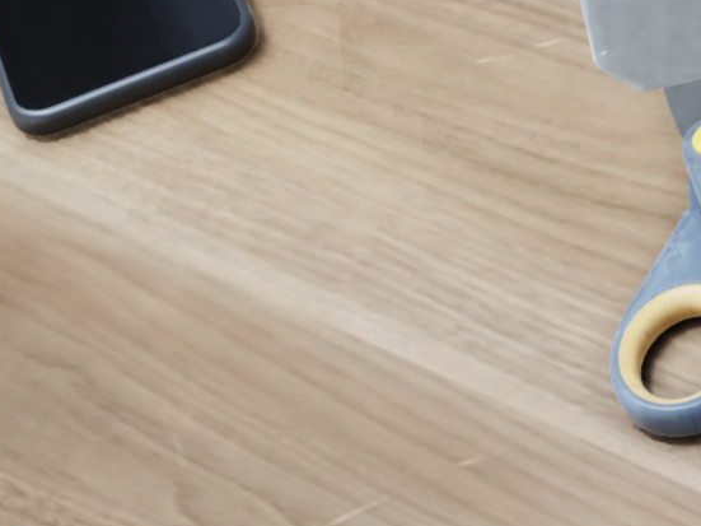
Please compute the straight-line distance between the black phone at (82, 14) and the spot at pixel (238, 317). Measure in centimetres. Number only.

14

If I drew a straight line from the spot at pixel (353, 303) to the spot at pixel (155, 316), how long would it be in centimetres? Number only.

6

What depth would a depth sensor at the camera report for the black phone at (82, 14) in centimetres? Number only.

157

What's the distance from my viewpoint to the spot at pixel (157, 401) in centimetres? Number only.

145

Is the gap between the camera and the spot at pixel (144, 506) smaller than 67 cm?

nope

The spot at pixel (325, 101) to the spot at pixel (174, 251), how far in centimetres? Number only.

7

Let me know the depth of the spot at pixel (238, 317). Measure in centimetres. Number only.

147

